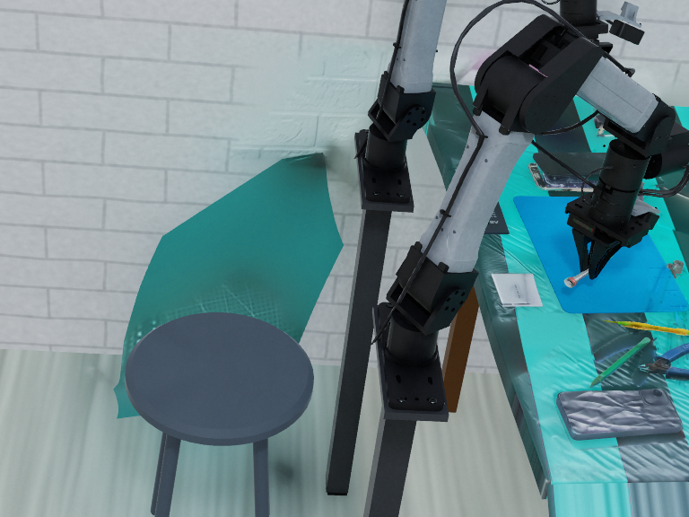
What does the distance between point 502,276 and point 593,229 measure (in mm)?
160

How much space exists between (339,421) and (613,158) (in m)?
0.846

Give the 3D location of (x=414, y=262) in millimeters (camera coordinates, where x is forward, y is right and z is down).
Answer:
(1534, 86, 5)

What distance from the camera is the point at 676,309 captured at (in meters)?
1.766

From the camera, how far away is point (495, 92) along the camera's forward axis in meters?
1.433

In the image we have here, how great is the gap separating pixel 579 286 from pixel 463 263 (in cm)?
33.7

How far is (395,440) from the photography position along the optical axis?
1.666 meters

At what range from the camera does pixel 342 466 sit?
233.9cm

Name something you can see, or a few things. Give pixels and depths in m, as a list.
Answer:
- phone housing (535,174): 2.018 m
- green plastic spudger (632,352): 1.667 m
- silver battery (519,284): 1.773 m
- blue handled cutters (676,373): 1.644 m
- yellow screwdriver (658,328): 1.718 m

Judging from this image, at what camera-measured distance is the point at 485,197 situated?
1.479 metres

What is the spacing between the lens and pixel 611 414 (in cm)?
155.7

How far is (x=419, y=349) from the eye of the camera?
156.1 cm

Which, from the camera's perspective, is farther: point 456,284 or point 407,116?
point 407,116

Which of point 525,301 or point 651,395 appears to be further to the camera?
point 525,301

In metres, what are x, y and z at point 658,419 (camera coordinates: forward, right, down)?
(1.559, 0.393, 0.202)

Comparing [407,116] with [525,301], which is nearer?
[525,301]

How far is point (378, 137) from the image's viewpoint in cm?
191.6

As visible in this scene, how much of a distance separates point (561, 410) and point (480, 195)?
0.988 ft
